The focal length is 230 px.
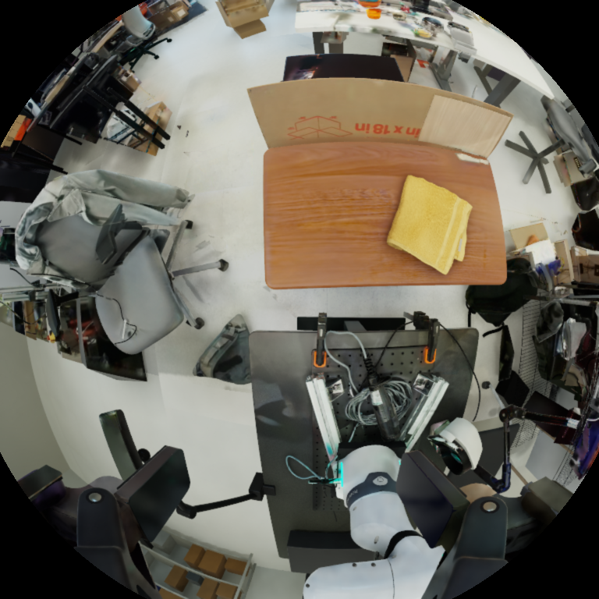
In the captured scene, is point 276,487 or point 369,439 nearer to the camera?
point 369,439

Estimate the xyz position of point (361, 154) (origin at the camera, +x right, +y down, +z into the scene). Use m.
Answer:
(0.140, -0.326, 0.439)

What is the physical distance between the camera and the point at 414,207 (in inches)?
16.23

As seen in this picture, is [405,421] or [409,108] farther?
[405,421]

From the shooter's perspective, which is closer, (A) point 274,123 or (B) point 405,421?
(A) point 274,123

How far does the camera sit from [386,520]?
9.67 inches

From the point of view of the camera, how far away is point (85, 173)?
0.30m

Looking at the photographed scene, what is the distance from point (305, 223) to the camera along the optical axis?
46.9 cm

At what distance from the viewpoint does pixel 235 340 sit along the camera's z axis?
1.18 meters

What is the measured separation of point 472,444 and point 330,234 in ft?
1.89

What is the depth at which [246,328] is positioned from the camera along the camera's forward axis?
3.979 feet

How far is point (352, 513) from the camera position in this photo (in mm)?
304

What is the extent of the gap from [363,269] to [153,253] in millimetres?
783

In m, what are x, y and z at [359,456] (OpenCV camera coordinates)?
(0.137, 0.362, 0.437)

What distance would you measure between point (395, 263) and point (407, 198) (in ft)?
0.46

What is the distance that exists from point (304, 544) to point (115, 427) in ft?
2.69

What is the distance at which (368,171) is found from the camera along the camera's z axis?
44.1cm
